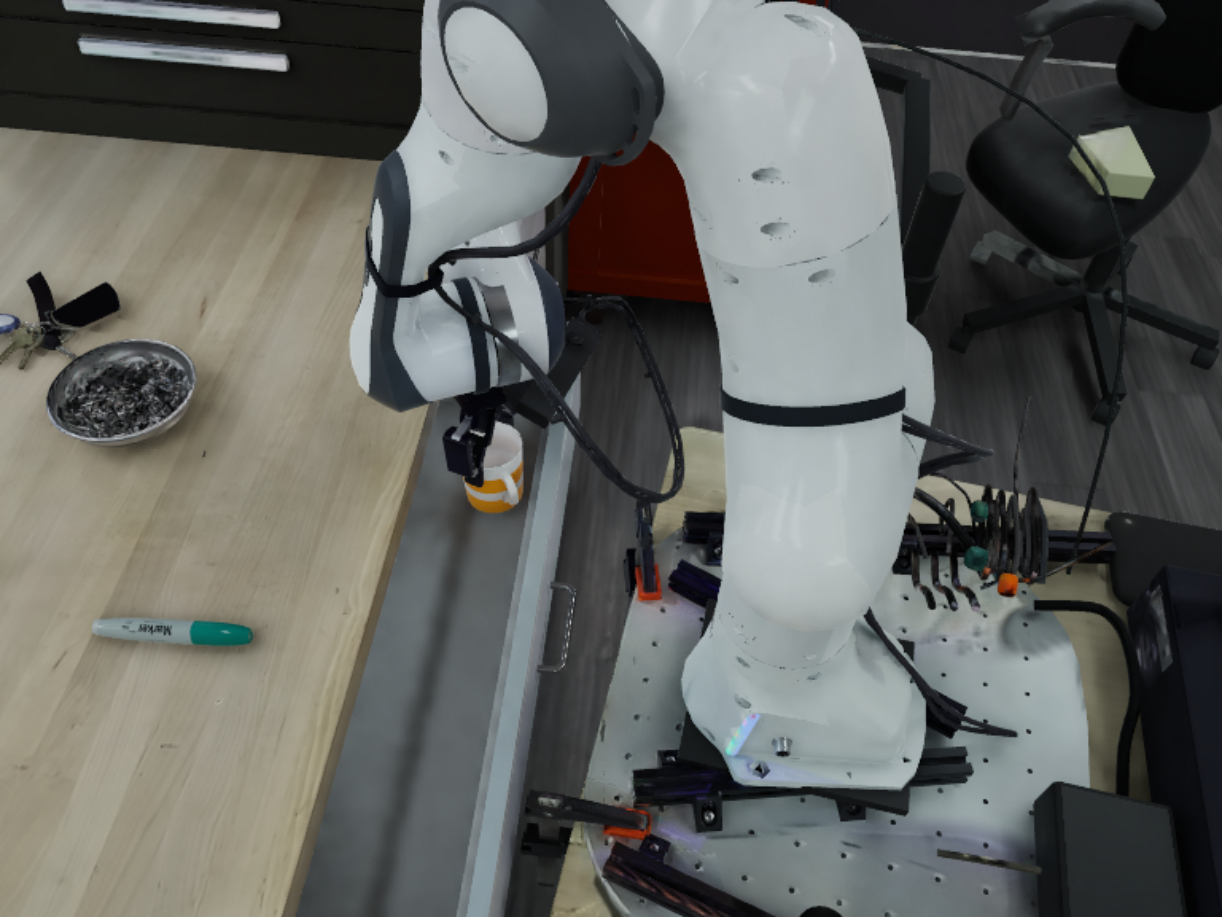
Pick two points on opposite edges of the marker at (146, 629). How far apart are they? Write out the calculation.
Real span ≈ 8.5 cm
Opposite edges: (92, 626), (188, 632)
Apparent span = √((188 - 92)² + (632 - 626)²) = 96 px
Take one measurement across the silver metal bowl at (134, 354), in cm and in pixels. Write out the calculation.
Real span ≈ 14.4 cm
Opposite edges: (47, 393), (192, 393)
Apparent span = 192 - 47 = 145 px
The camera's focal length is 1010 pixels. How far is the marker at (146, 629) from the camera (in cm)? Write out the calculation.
Depth = focal length × real span / apparent span = 1010 × 8.5 / 96 = 89.4 cm
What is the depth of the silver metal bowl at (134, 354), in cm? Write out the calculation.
Depth = focal length × real span / apparent span = 1010 × 14.4 / 145 = 100.3 cm
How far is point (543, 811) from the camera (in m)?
0.862
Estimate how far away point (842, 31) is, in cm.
48.6
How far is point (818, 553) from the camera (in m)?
0.586
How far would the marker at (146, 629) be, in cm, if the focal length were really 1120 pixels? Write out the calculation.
Depth = focal length × real span / apparent span = 1120 × 8.5 / 96 = 99.2 cm
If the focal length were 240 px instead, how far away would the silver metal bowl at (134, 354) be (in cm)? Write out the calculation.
Depth = focal length × real span / apparent span = 240 × 14.4 / 145 = 23.8 cm
